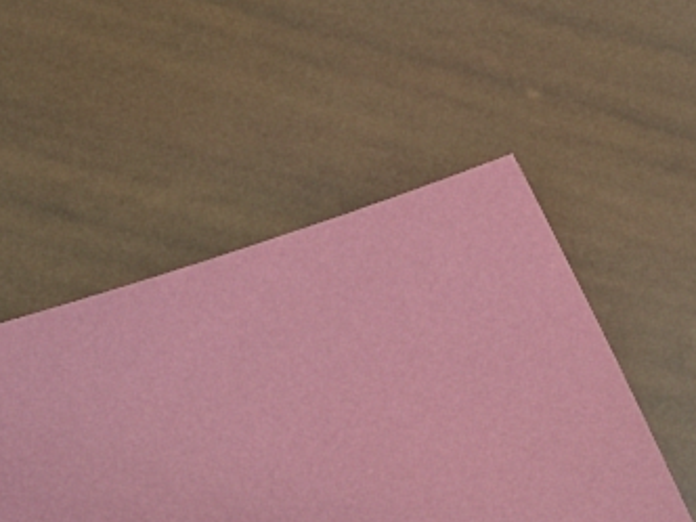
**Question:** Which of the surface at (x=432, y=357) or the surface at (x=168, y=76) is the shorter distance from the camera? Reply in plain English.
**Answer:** the surface at (x=432, y=357)

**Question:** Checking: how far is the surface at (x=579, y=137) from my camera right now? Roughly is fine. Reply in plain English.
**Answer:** The surface at (x=579, y=137) sits about 0.14 metres away.

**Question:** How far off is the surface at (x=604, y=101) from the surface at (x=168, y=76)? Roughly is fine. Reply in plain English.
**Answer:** I'd say 0.07 metres.

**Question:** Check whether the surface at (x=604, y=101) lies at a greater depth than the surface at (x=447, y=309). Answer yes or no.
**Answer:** yes

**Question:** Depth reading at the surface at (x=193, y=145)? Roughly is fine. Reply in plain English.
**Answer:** I'd say 0.14 metres.

